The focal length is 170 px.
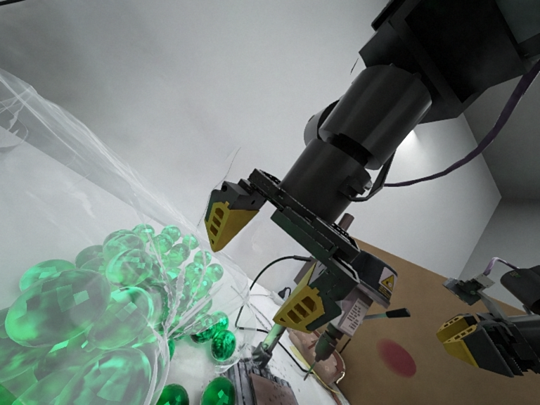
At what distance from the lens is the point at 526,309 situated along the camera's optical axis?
1.000ft

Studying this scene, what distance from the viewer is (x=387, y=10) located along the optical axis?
127 millimetres

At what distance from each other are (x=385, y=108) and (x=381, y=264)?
11.44 inches

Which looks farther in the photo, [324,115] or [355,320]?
[355,320]

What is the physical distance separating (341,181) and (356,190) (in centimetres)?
1.1

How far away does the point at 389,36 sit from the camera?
0.109 metres

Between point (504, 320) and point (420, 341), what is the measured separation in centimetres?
33.6

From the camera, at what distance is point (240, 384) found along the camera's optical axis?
314mm

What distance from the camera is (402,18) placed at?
103mm

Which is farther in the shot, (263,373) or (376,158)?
(263,373)

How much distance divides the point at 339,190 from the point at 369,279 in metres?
0.263

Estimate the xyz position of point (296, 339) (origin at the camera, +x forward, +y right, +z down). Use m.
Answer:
(0.620, 0.095, 0.493)

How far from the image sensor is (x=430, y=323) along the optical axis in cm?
52.2

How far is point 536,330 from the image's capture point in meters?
0.263

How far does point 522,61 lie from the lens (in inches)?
3.58

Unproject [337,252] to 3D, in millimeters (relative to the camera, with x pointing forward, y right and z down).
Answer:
(115, 45, 33)

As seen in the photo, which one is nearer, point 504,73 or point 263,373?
point 504,73

